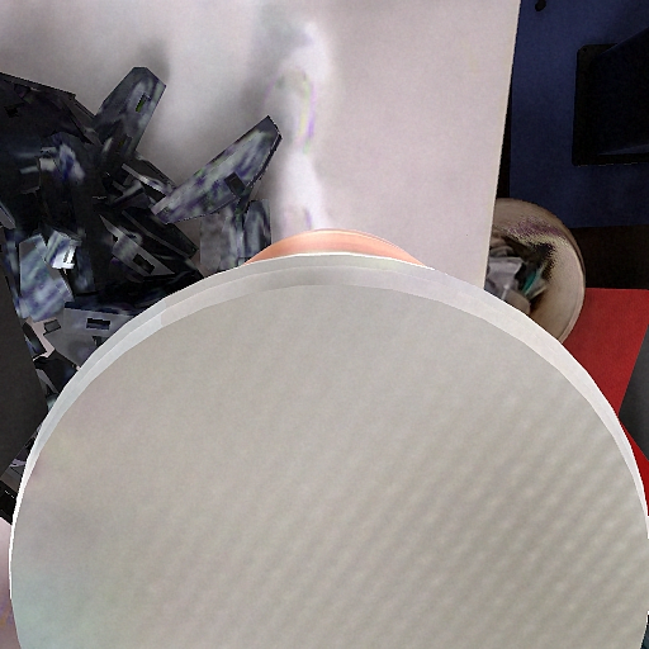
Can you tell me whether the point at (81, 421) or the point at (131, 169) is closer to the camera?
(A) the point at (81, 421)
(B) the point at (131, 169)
(A)
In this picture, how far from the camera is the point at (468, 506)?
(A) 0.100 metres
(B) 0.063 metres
(B)
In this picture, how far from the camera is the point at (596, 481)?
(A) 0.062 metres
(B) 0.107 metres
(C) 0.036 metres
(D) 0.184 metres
(A)
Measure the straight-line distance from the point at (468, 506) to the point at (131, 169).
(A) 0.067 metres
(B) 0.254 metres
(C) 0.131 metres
(B)
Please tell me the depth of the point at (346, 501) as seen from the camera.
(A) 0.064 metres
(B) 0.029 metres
(A)
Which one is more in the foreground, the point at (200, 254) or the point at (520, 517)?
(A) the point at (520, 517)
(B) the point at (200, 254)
(A)
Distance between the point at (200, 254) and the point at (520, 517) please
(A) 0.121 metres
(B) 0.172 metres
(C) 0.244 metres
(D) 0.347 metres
(C)
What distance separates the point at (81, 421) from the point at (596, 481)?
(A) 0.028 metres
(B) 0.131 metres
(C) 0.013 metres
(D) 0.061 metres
(D)
